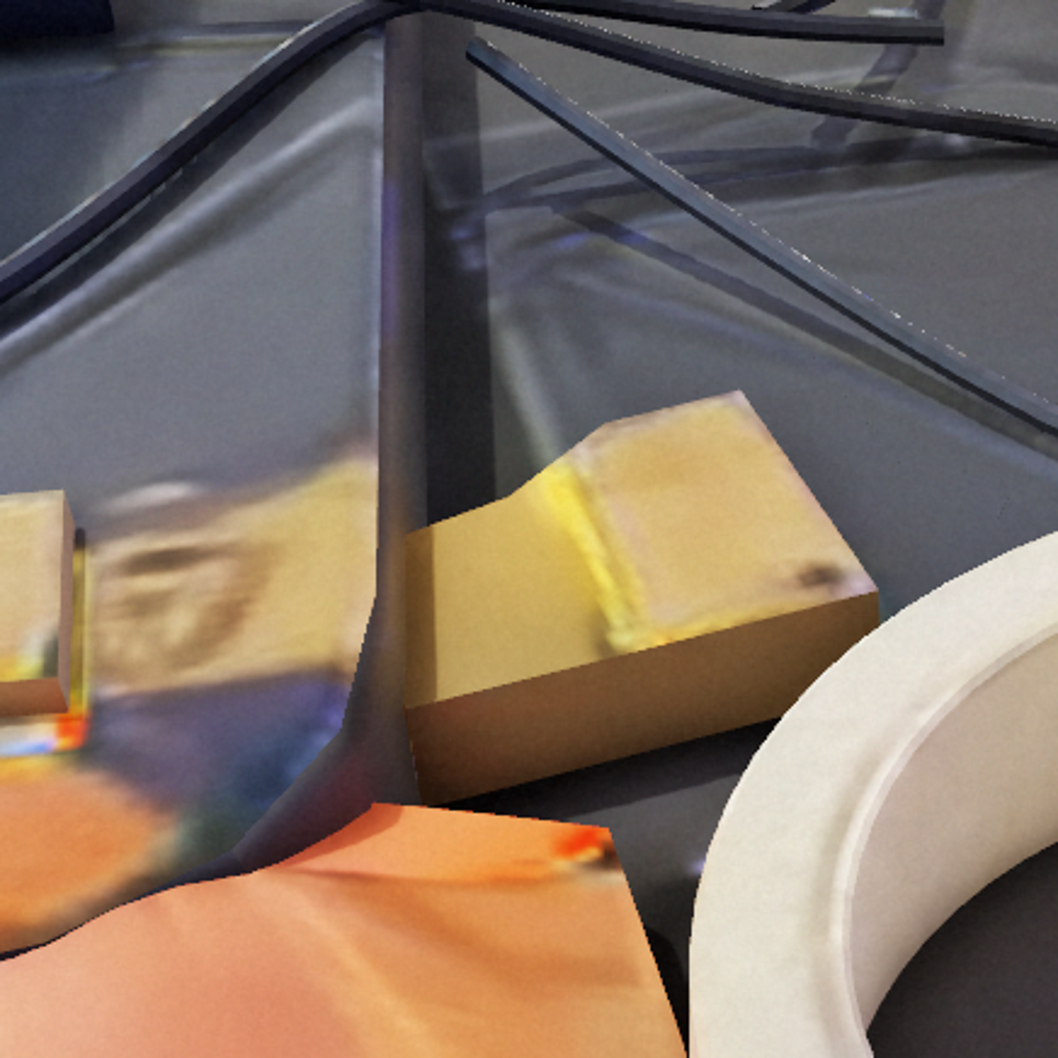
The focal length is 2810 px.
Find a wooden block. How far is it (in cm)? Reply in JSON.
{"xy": [530, 673], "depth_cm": 21.8}
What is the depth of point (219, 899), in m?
0.187
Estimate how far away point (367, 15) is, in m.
0.297
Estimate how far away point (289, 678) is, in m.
0.205
